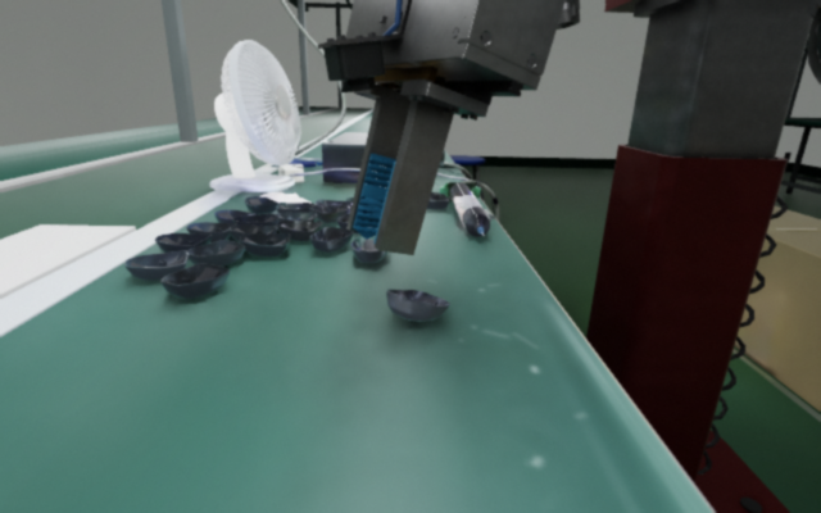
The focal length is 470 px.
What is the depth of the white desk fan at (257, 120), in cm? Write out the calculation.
Physical size ≈ 20.4 cm
Endpoints: (254, 192), (261, 44)
Size in pixels = √((261 − 254)² + (192 − 44)²) = 148 px
Depth = focal length × physical size ÷ size in pixels = 470 × 20.4 ÷ 148 = 64.8 cm
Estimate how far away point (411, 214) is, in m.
0.253
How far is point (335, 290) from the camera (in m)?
0.358
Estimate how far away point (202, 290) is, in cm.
33.3
